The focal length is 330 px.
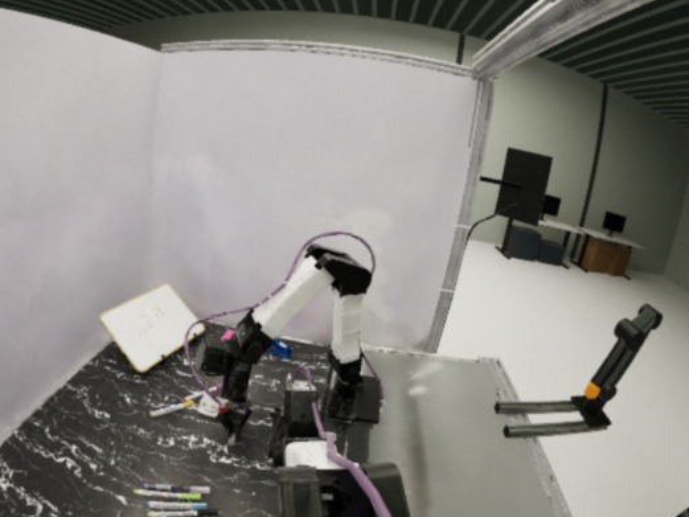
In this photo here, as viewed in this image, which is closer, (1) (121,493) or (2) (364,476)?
(2) (364,476)

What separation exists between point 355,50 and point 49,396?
1321 mm

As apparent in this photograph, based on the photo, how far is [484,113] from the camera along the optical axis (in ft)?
2.868

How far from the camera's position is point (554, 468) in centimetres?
135.5

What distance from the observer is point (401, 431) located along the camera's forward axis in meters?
0.773

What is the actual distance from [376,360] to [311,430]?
636 mm

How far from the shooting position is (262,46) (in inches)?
34.01

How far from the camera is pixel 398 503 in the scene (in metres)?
0.196

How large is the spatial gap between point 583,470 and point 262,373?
6.160 feet

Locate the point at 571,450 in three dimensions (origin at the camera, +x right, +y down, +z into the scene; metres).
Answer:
(1.360, 1.188, 1.467)

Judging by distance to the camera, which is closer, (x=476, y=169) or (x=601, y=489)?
(x=476, y=169)

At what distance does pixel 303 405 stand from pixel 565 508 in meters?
0.689

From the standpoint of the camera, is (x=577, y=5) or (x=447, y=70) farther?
(x=447, y=70)

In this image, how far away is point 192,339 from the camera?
96.7 cm

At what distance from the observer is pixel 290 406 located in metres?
0.476

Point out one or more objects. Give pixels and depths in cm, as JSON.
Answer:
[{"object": "whiteboard", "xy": [160, 325], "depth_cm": 91.3}]

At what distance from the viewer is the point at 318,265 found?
25.65 inches

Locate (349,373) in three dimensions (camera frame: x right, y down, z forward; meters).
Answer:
(0.012, 0.282, 0.787)
